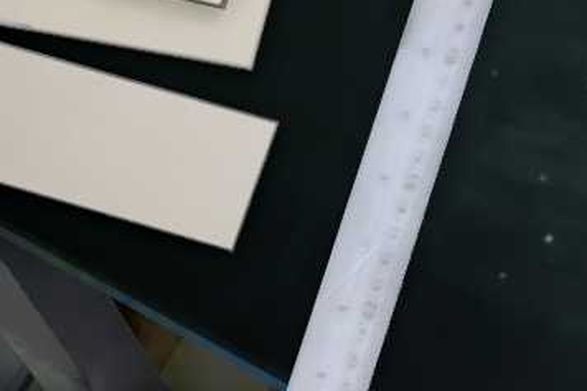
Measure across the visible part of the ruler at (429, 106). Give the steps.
Real span: about 2.8 cm
Opposite edges: (384, 92), (456, 115)
Apparent span = sqrt((456 - 384)^2 + (115 - 92)^2) = 76 px
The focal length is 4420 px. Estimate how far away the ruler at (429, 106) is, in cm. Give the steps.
Distance from the camera = focal length * real span / apparent span = 4420 * 2.8 / 76 = 162.8 cm
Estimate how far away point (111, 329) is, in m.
2.084
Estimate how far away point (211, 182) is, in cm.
159.4
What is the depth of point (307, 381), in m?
1.563
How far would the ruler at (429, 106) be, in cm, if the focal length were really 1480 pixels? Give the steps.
Distance from the camera = focal length * real span / apparent span = 1480 * 2.8 / 76 = 54.5 cm
